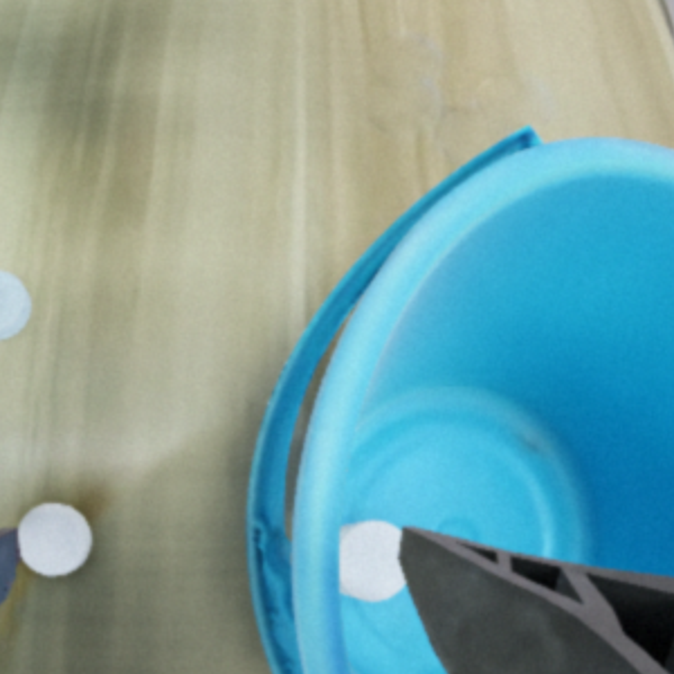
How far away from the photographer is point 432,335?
234mm

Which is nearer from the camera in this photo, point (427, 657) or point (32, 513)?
point (32, 513)

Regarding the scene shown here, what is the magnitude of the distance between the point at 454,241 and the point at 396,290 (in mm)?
22

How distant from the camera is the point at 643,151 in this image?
0.163 meters

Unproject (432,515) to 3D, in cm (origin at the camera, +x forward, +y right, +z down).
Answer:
(30.6, 4.7, 8.2)

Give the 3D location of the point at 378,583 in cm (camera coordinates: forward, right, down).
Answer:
(26.3, 1.9, 10.0)

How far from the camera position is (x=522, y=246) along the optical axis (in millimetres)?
193

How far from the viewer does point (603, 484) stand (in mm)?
309

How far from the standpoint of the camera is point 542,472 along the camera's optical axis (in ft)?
1.070

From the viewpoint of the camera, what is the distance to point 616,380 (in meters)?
0.269

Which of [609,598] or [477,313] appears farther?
[477,313]

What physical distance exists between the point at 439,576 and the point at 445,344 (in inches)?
7.56

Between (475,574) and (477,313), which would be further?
(477,313)

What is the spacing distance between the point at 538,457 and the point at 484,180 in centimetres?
21.3

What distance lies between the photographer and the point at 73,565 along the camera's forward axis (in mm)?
256

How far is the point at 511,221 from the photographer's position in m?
0.172

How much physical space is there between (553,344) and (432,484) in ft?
0.296
